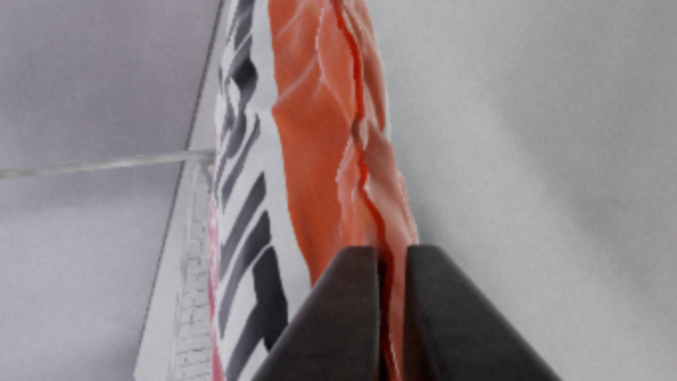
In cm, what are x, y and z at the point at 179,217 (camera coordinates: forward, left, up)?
(73.7, 13.2, -2.3)

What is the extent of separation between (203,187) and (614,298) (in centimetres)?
43.0

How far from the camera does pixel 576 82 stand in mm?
284

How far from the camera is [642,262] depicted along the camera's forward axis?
0.269 m

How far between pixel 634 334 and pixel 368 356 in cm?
24.5

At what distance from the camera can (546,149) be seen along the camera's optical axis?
0.302m

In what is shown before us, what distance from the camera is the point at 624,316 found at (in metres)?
0.279

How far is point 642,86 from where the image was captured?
25.9cm

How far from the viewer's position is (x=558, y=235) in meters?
0.302

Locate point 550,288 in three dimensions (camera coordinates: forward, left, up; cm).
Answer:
(31.0, -7.6, -3.5)

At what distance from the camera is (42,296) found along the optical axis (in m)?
0.846

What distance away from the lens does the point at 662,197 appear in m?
0.258

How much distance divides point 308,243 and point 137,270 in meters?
0.799

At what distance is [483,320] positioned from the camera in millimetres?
57

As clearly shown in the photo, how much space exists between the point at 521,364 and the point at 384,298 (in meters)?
0.023

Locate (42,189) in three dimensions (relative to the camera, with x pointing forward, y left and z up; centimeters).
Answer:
(70.8, 23.6, 0.0)
